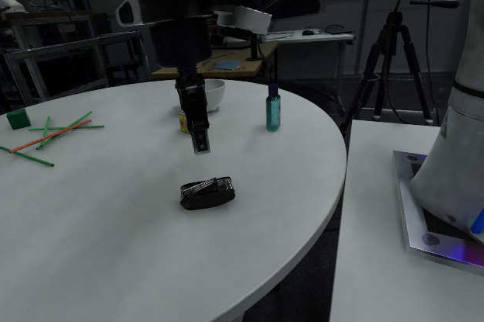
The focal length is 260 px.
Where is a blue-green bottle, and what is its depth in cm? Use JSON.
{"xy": [274, 107], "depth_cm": 61.7}
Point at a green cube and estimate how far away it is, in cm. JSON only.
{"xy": [23, 119], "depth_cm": 83.0}
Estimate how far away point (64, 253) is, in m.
0.360
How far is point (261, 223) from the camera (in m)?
0.377
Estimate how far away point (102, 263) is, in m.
0.339
